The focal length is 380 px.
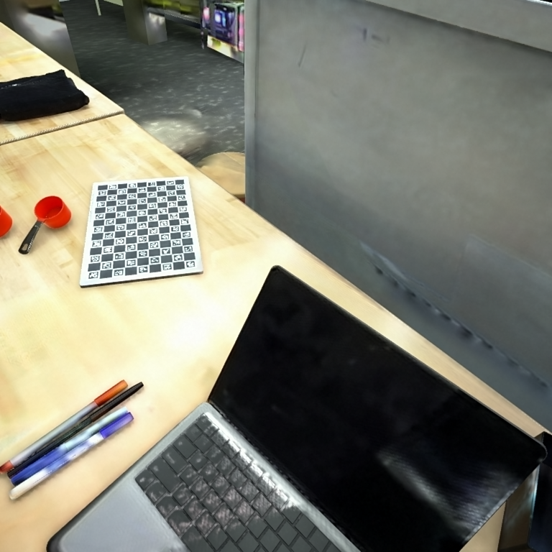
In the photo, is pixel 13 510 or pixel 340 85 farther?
pixel 340 85

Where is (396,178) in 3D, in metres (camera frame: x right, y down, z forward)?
(0.219, -0.177, 0.684)

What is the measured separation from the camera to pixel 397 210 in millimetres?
717

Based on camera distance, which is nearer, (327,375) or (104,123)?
(327,375)

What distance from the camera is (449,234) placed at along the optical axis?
662 mm

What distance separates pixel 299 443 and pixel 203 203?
21.15 inches

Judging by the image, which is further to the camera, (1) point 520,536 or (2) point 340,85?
(2) point 340,85

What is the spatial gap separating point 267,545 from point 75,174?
0.802 metres

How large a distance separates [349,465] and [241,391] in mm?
150

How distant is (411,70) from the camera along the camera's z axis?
57.2cm

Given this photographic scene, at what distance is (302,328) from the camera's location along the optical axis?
0.417 meters

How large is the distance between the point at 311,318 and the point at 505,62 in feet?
1.363

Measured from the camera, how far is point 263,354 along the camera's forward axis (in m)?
0.446

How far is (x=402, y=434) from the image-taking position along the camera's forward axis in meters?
0.367

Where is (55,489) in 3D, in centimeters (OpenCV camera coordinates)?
(-24.6, 23.8, 42.1)

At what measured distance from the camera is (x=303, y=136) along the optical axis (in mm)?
798

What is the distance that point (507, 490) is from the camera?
1.061 ft
